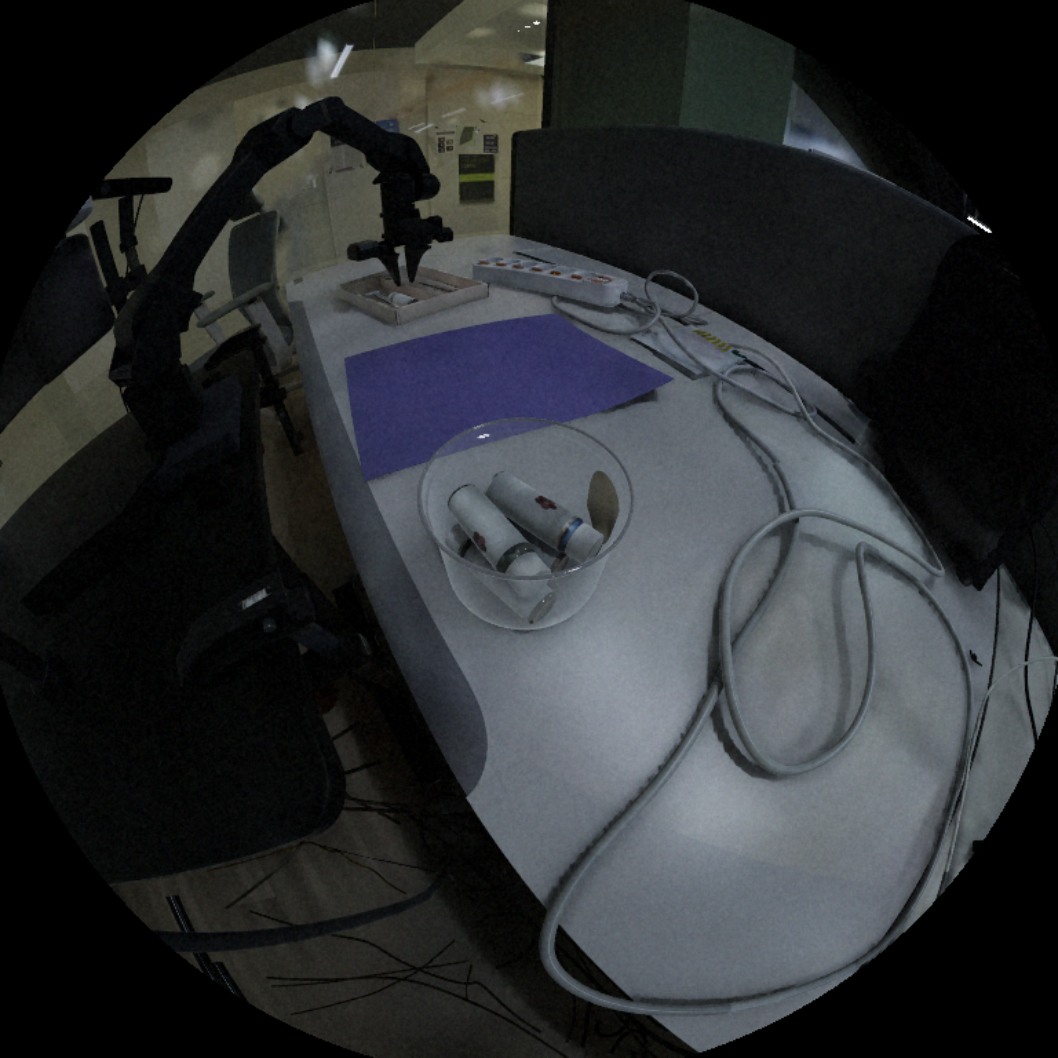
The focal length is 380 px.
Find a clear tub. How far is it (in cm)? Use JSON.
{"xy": [584, 462], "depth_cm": 23.2}
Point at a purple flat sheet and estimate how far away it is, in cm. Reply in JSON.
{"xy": [543, 361], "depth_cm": 42.0}
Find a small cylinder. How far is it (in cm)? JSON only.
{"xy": [537, 515], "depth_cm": 21.9}
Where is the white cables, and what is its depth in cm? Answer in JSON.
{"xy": [730, 650], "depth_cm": 20.2}
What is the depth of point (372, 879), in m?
0.551
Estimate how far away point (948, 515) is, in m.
0.260
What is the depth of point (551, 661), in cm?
21.3
